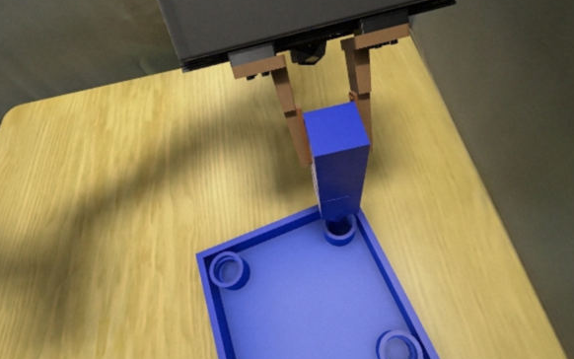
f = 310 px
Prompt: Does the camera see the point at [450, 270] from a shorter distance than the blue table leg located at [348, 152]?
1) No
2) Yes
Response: 1

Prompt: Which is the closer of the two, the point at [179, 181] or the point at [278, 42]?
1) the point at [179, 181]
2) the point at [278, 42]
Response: 2

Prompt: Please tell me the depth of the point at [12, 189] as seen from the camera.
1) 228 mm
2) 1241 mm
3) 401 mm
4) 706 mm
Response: 3

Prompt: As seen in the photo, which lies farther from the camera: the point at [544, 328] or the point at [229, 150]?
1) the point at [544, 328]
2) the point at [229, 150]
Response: 2

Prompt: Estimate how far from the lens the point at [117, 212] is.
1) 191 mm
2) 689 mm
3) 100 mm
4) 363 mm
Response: 4

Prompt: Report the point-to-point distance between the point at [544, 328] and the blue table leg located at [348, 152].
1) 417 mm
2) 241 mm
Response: 2

